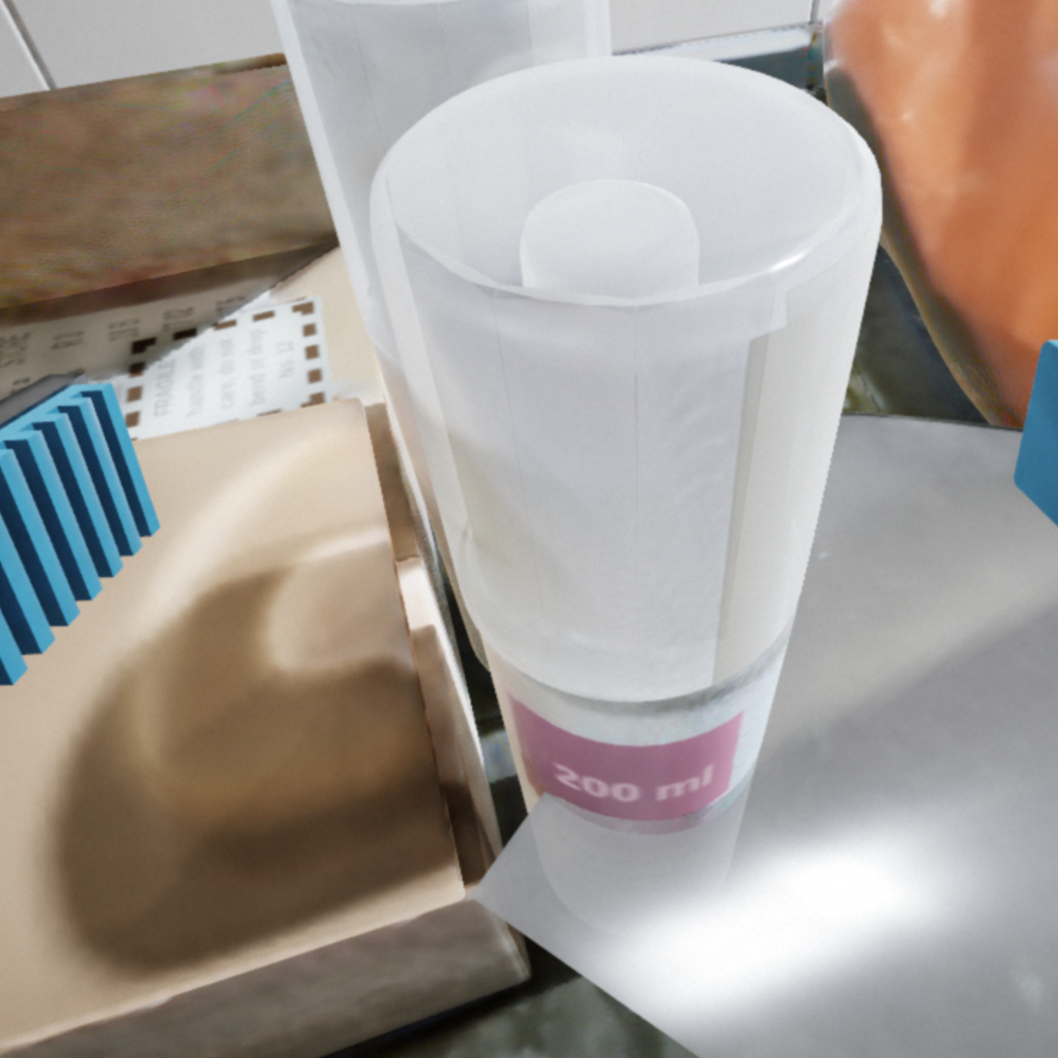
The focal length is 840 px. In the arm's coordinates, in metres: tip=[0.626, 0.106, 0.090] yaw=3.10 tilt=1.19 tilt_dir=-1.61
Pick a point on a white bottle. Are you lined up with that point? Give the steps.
White bottle: at (694, 730)
Where the gripper would land if lowered straight down: (591, 598)
Error right in the picture: about 0.013 m
Error up in the picture: about -0.007 m
Picture right, in the arm's axes = (cos(yaw), sin(yaw)) = (cos(3.10), sin(3.10)) = (-0.999, 0.042)
Picture up, in the arm's axes = (-sin(yaw), cos(yaw)) = (-0.042, -0.999)
Move = error right * picture right + error up * picture up = 0.013 * (-0.999, 0.042) + (-0.007) * (-0.042, -0.999) = (-0.013, 0.008) m
Goal = tip + move = (0.626, 0.106) + (-0.013, 0.008) = (0.613, 0.114) m
Distance to move = sqrt((-0.013)^2 + 0.008^2) = 0.015 m
Lined up (within 0.02 m)? 0.015 < 0.02, so yes
